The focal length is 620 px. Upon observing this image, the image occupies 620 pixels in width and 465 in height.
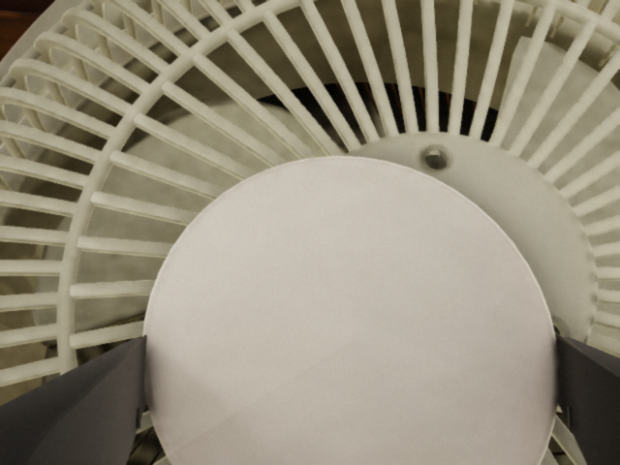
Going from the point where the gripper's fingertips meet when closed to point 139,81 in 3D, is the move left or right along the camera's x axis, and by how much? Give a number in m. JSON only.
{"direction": "left", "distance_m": 0.040}

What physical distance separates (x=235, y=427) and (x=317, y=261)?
0.025 metres

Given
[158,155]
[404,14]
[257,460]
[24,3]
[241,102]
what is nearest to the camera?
[257,460]

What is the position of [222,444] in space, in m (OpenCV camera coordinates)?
(-0.011, 0.027, 0.079)

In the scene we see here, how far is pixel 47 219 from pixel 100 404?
138mm

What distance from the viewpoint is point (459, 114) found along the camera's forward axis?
0.412ft

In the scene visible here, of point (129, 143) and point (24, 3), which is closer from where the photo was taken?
point (129, 143)

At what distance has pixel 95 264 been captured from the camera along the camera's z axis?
0.498ft

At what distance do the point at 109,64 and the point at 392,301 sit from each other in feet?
0.267

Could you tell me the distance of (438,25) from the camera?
209 millimetres

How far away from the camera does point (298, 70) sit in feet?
0.424

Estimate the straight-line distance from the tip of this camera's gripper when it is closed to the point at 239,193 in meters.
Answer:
0.026

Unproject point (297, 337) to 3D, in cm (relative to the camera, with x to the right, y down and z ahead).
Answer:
(-0.2, 1.4, 8.3)

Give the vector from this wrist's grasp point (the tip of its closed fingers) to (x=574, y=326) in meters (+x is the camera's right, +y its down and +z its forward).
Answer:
(0.042, 0.001, 0.022)

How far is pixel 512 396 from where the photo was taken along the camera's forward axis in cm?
8.1

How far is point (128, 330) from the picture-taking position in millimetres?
108

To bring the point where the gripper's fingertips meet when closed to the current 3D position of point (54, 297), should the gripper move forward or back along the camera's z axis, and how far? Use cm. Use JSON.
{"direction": "forward", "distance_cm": 2.2}

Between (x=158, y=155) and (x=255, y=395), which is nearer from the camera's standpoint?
(x=255, y=395)

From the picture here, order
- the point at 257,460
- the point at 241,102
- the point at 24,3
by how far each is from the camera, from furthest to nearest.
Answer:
1. the point at 24,3
2. the point at 241,102
3. the point at 257,460

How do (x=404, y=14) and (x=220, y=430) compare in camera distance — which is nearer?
(x=220, y=430)

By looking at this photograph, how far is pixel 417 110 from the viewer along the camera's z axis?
25.2 centimetres

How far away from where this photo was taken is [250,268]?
3.38 inches

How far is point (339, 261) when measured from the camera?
0.086 m

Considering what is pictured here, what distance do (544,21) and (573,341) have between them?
3.17 inches

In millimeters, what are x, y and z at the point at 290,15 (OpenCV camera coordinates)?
(-6, -71, 201)

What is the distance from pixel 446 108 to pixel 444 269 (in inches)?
6.95
